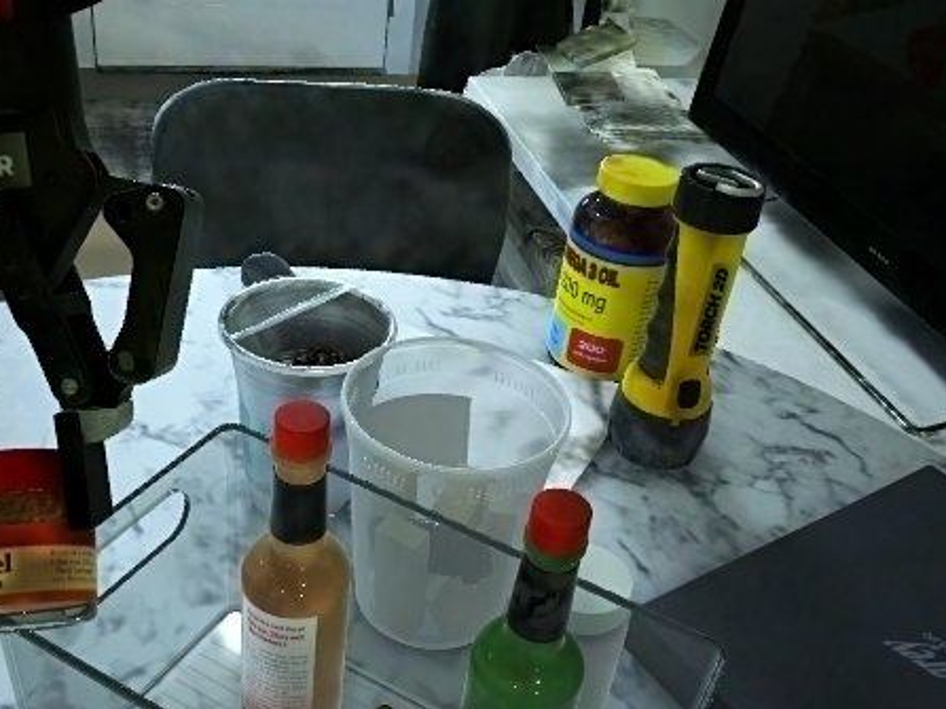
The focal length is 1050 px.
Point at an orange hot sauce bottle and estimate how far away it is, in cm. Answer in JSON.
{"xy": [297, 695], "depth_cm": 48.1}
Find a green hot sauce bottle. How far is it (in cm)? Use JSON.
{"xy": [506, 688], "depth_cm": 42.0}
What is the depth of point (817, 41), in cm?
129.9
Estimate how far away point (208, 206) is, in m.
1.231
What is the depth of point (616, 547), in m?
0.648
